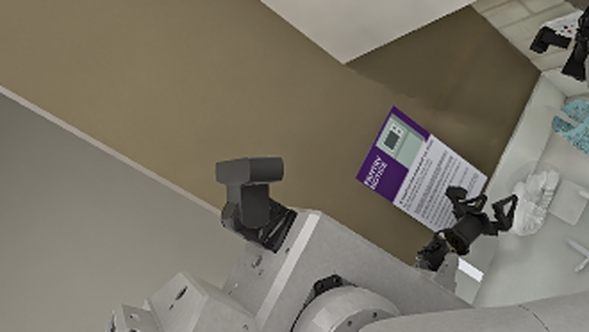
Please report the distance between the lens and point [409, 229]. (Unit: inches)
46.7 inches
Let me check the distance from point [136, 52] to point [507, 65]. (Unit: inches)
38.1 inches
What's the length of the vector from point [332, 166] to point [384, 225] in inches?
8.0 inches
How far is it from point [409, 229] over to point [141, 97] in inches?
27.9 inches
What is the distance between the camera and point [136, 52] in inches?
37.0 inches
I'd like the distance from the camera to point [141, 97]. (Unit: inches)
37.0 inches
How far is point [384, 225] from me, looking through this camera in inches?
45.6 inches
